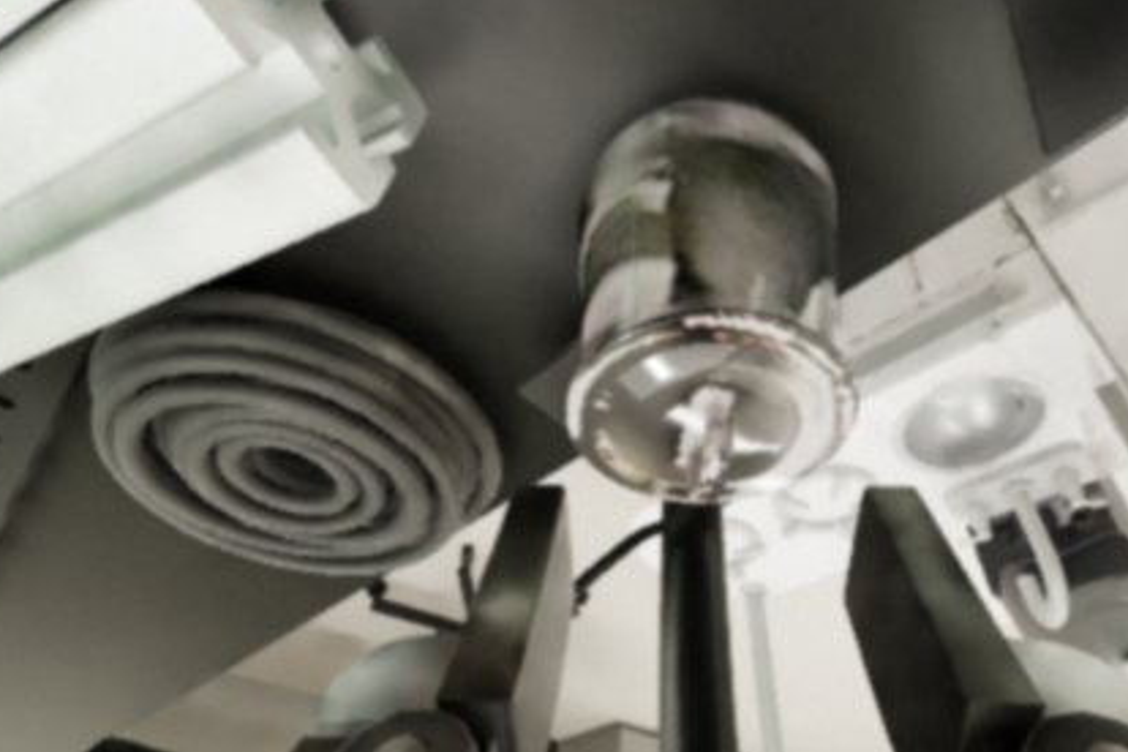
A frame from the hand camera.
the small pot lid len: 2.1 in
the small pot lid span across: 1.3 in
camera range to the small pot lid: 4.5 in
